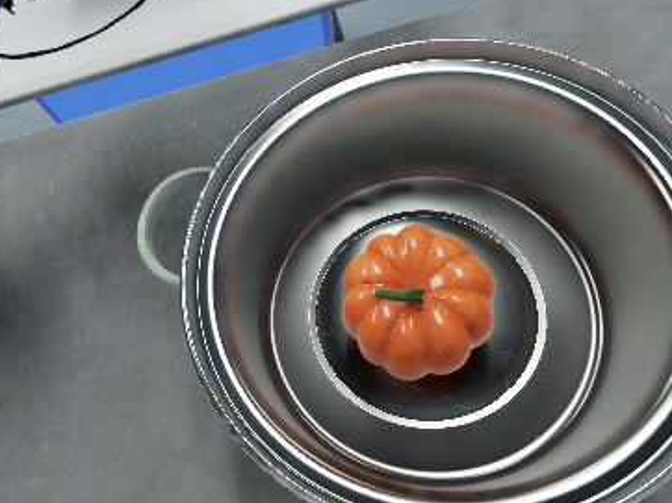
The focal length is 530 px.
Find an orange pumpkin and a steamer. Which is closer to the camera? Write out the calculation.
Orange pumpkin: at (392, 307), depth ≈ 26.4 cm
Steamer: at (581, 245), depth ≈ 30.3 cm
Compare the depths: 26.4 < 30.3
Closer: orange pumpkin
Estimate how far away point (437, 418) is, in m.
0.293
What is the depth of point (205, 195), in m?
0.266
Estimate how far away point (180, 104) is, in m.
0.464
